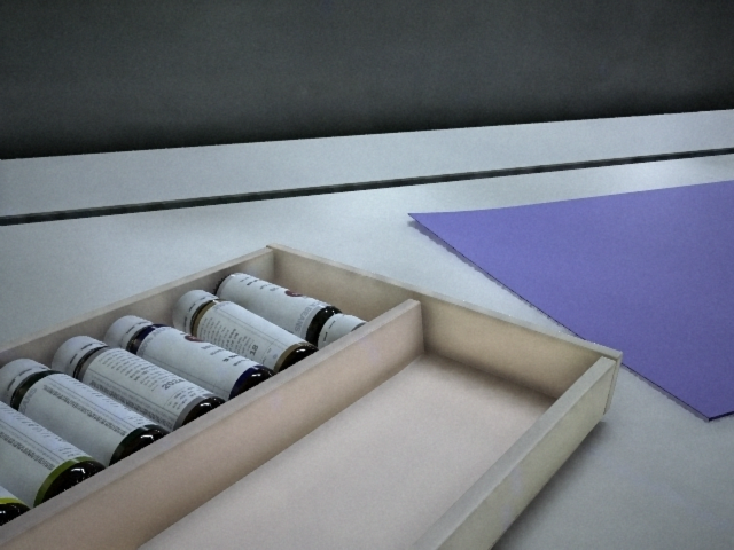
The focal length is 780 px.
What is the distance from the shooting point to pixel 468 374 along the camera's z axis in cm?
32.7

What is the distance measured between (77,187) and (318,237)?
20.2 centimetres

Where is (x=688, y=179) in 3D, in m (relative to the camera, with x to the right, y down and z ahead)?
(0.264, -0.078, 0.643)

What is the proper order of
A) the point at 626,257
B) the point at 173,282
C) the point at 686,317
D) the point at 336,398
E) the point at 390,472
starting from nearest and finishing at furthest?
the point at 390,472
the point at 336,398
the point at 173,282
the point at 686,317
the point at 626,257

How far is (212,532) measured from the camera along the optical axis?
0.776 feet

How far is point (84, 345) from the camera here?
0.968 ft

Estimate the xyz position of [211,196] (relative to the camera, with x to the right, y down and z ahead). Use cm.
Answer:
(-11.1, -5.6, 55.9)

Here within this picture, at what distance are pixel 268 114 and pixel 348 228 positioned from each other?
0.284 metres

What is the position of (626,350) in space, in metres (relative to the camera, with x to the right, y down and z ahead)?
(0.119, 0.034, 0.358)

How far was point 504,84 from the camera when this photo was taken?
84.2cm

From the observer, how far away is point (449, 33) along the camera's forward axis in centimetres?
79.4

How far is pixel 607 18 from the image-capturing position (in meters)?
0.866

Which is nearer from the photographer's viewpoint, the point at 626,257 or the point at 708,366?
the point at 708,366

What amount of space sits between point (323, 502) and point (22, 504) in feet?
0.292

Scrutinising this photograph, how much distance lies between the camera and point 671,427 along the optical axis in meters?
0.302

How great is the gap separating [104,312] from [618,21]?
74.2 cm

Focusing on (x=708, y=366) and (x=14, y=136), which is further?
(x=14, y=136)

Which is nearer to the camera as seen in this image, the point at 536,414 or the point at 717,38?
the point at 536,414

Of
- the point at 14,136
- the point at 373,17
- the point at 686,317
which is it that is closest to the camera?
the point at 686,317

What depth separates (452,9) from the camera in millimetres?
786

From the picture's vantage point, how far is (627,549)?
239mm

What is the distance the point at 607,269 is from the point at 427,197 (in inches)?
6.47

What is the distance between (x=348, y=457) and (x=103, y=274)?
21.3cm
